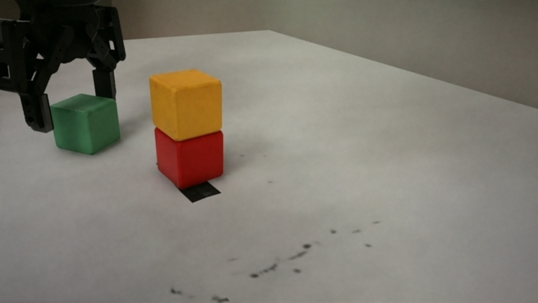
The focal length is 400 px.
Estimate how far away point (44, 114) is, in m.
0.371
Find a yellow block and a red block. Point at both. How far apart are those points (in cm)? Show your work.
Yellow block: pixel (175, 96), depth ≈ 32.6 cm
Red block: pixel (204, 158), depth ≈ 36.8 cm
Offset in the image plane ≈ 5.4 cm
Depth offset = 36.8 - 32.6 = 4.2 cm
Total distance = √(offset in the image plane² + depth offset²) = √(5.4² + 4.2²) = 6.8 cm
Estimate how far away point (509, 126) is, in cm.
55.0
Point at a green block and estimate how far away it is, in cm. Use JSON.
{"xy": [92, 113], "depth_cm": 40.4}
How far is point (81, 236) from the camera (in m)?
0.301
